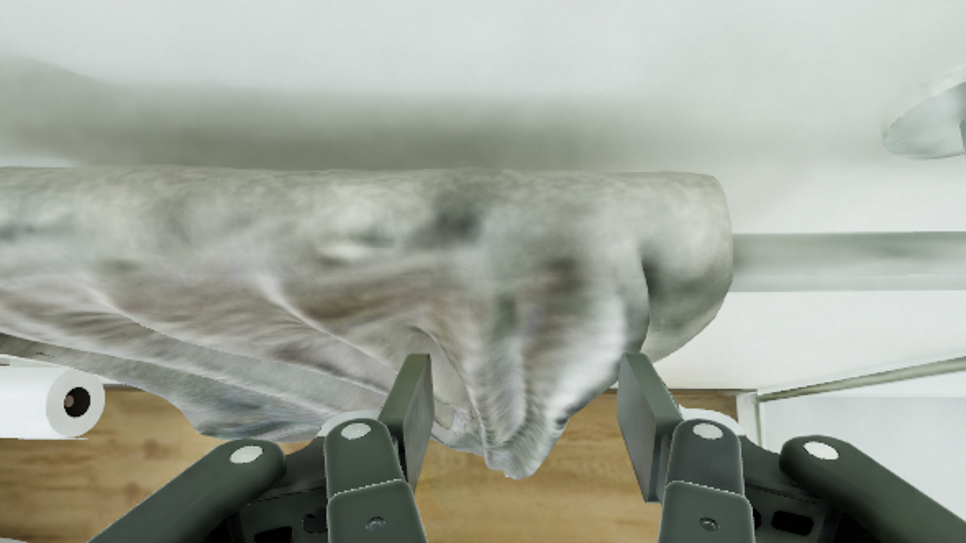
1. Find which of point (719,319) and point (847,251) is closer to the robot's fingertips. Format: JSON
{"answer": "point (847,251)"}
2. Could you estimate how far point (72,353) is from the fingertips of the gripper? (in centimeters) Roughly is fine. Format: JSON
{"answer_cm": 24}
